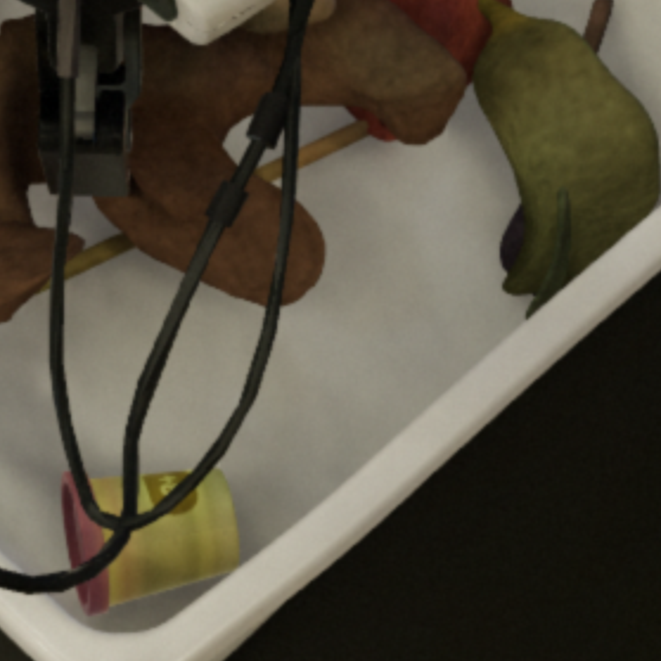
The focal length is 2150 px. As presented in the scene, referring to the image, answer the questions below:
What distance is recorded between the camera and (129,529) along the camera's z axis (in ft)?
2.226

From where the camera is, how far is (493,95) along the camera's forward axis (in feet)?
2.774

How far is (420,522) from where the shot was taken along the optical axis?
819 millimetres

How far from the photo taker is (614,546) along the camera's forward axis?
32.20 inches

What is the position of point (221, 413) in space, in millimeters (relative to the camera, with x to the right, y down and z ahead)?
(-42, 32, 832)

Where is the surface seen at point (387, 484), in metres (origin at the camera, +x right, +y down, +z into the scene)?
(0.019, 0.051, 0.709)

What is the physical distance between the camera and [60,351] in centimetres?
69.0

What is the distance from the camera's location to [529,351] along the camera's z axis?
2.403 feet

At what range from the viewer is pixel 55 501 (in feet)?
2.667

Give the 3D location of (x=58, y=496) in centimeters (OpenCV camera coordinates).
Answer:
(-10.1, 6.2, 81.4)

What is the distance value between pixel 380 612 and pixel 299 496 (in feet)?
0.177

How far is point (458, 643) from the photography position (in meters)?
0.798

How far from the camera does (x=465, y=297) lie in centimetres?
85.8
